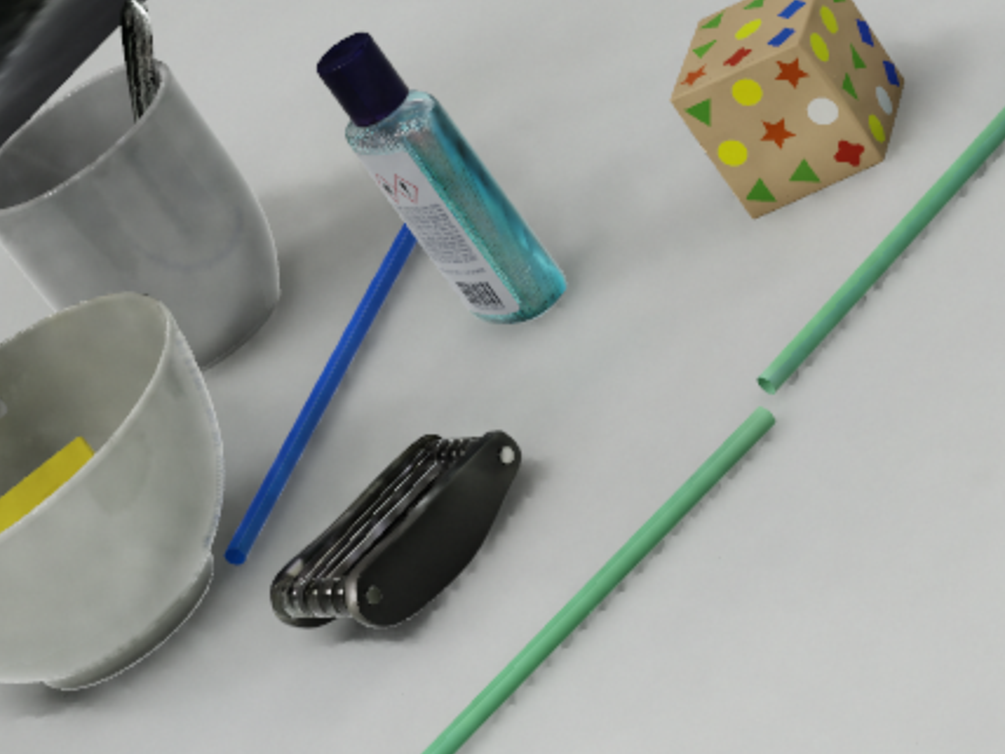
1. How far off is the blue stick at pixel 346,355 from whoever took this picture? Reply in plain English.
Maybe 2.08 m.
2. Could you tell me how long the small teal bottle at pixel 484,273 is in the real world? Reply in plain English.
around 0.09 m
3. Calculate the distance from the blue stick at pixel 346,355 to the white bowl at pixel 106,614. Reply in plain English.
Somewhere around 0.18 m.
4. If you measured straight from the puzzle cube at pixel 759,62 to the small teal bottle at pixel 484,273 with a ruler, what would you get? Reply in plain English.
Around 0.13 m.
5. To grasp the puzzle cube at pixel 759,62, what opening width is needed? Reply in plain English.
My estimate is 0.07 m.
